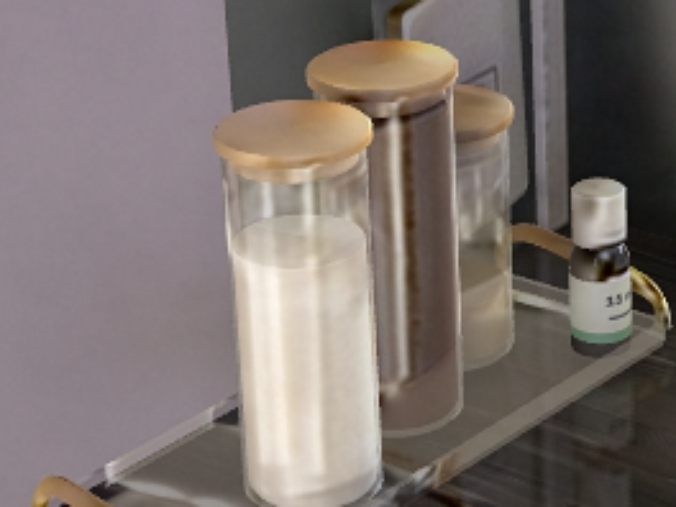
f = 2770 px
What is the distance between the camera and the tall glass jar at column 313, row 247 in centimeters?

105

From the camera's point of view, is the spot at column 8, row 259 or the spot at column 559, row 503 farther away?

spot at column 8, row 259

Are the camera and the small dark bottle at column 590, row 318 separated by more than 86 cm?

Yep

Estimate depth: the spot at column 608, row 423. (Unit: centimeters)

117

What is the distance between the small dark bottle at column 590, row 318 and the tall glass jar at column 313, row 247, measured point to point in centimeters?

20

how far between the spot at column 47, row 387 and the spot at column 331, row 149
(Unit: centimeters)

46

